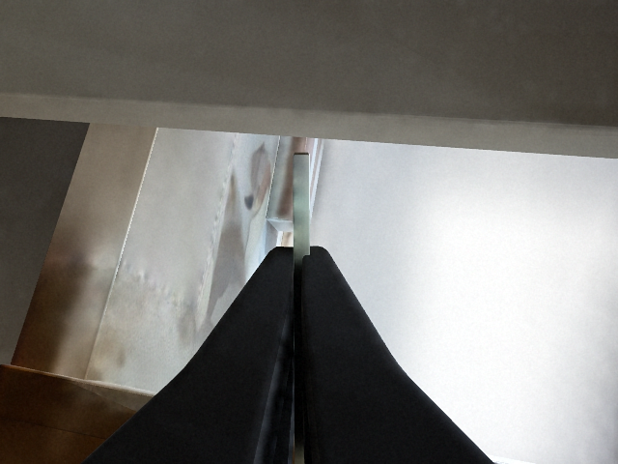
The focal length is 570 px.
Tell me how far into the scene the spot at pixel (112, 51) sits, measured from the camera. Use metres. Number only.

0.217

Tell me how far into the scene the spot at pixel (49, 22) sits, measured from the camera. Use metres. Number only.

0.228

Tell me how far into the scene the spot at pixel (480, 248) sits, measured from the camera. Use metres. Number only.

0.538

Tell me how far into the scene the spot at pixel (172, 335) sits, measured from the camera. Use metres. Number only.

0.320

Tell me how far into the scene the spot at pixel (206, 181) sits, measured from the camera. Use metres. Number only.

0.344

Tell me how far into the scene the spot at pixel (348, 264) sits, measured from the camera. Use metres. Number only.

0.554

